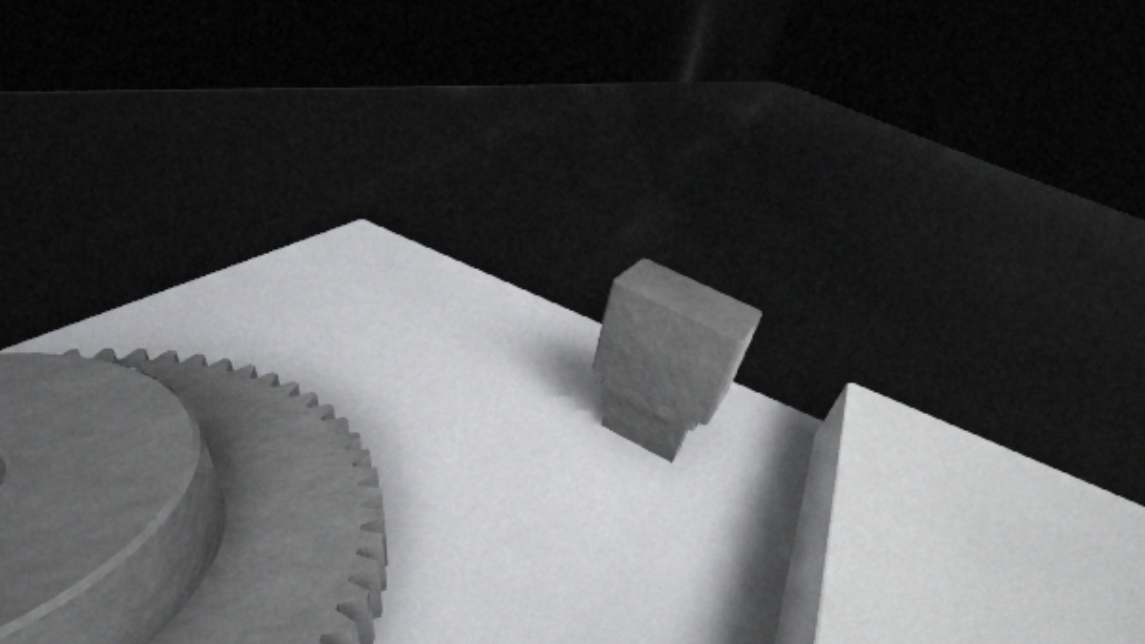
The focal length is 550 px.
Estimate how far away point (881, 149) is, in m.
0.401
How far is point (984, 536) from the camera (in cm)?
7.7
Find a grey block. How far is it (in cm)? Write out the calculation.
Position in the image: (677, 355)
Edge pixels: (600, 333), (727, 391)
Apparent size = sqrt((727 - 600)^2 + (391 - 333)^2) = 140 px
Actual size ≈ 2.1 cm
Distance = focal length * actual size / apparent size = 550 * 2.1 / 140 = 8.2 cm
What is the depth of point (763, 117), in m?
0.383
